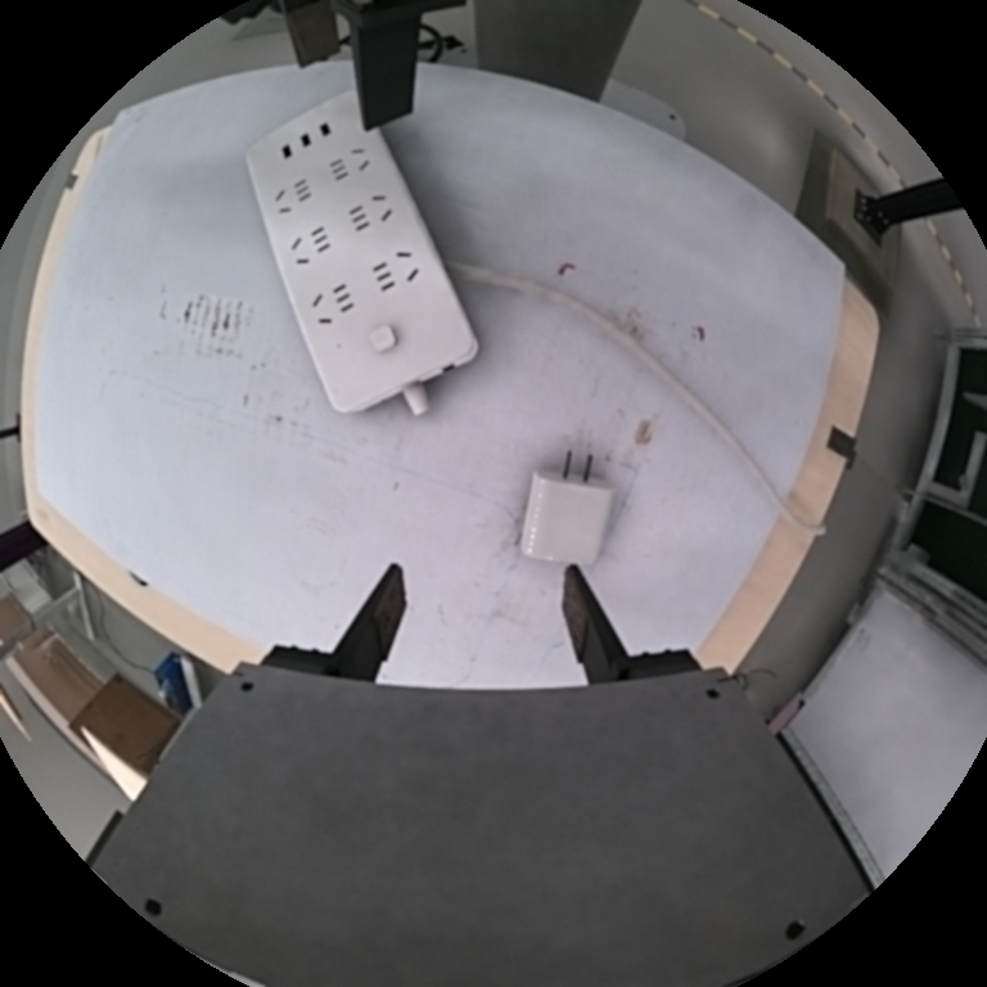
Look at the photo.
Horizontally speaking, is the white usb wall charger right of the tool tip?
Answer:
yes
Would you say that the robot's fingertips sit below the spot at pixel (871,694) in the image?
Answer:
no
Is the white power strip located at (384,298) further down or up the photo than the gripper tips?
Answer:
up
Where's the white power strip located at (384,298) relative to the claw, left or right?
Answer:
left
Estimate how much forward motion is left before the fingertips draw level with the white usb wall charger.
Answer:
3.8 centimetres
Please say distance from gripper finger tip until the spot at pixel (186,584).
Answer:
29.3 centimetres
